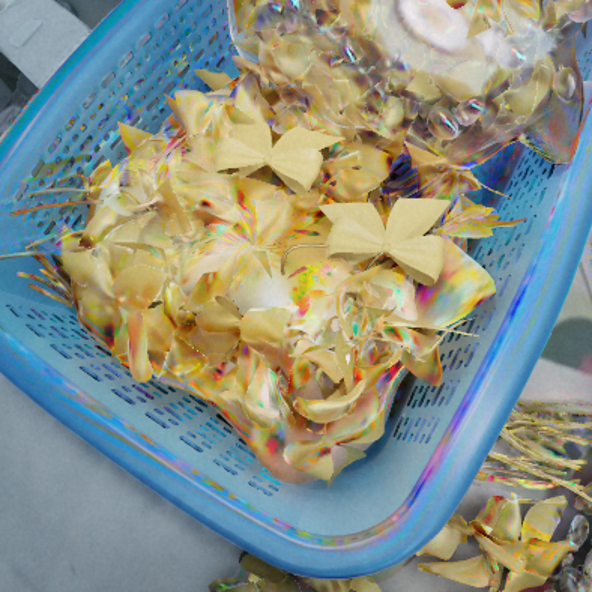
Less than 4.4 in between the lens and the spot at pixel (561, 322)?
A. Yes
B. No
B. No
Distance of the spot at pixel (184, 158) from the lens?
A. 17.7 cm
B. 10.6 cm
A. 17.7 cm
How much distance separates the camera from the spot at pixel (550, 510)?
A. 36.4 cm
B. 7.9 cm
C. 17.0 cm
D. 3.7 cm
C. 17.0 cm
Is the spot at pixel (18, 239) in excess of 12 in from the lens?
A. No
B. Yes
A. No
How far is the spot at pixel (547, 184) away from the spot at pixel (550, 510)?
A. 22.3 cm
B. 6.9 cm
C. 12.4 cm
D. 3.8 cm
C. 12.4 cm
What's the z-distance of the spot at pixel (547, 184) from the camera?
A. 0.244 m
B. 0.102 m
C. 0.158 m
C. 0.158 m
